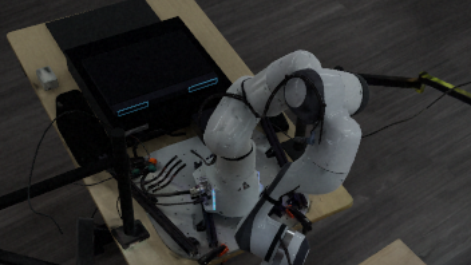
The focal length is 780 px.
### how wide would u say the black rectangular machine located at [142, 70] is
Roughly 1.2 feet.

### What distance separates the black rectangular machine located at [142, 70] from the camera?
Looks like 8.2 feet.

